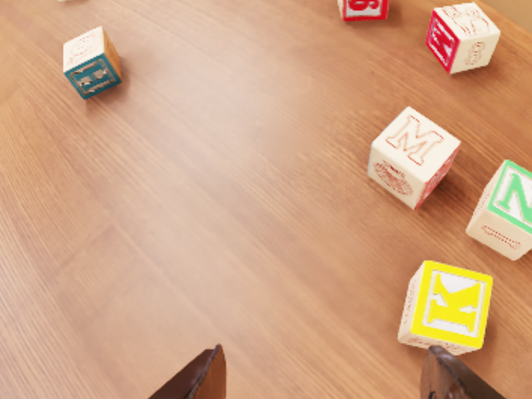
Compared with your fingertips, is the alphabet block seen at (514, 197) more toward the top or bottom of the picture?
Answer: top
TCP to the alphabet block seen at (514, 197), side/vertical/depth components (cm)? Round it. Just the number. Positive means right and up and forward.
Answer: [+8, +1, +8]
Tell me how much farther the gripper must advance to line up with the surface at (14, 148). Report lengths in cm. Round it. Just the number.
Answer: 16
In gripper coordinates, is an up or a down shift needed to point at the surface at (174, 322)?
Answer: down
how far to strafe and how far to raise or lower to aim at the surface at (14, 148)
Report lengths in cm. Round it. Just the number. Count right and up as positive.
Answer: [-21, +2]
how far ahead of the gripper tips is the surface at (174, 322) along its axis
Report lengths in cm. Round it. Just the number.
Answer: 7
